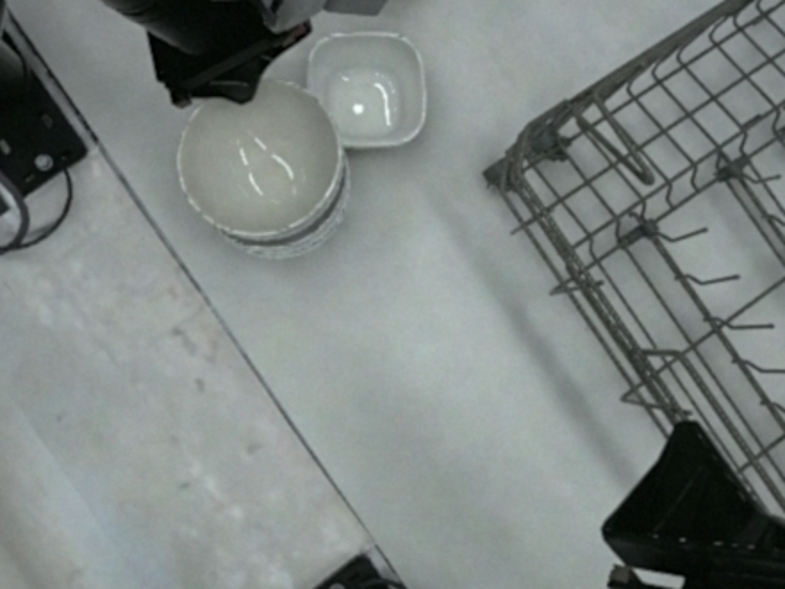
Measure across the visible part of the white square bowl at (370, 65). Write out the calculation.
True size ≈ 10.3 cm
Edge pixels: (366, 32), (366, 147)
Size in the image = 147 − 32 = 115 px
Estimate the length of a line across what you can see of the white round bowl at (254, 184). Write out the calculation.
True size ≈ 11.9 cm
Edge pixels: (184, 192), (338, 131)
Size in the image = √((338 − 184)² + (192 − 131)²) = 166 px
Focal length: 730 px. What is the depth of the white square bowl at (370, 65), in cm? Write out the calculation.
Depth = focal length × true size / size in the image = 730 × 10.3 / 115 = 65.4 cm
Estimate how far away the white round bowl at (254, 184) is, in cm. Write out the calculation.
Depth = focal length × true size / size in the image = 730 × 11.9 / 166 = 52.3 cm
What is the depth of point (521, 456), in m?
0.647
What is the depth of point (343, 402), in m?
0.637
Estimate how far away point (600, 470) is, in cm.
65.3
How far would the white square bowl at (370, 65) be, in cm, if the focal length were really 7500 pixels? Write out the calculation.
Depth = focal length × true size / size in the image = 7500 × 10.3 / 115 = 671.7 cm
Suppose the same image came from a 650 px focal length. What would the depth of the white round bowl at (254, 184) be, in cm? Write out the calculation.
Depth = focal length × true size / size in the image = 650 × 11.9 / 166 = 46.6 cm
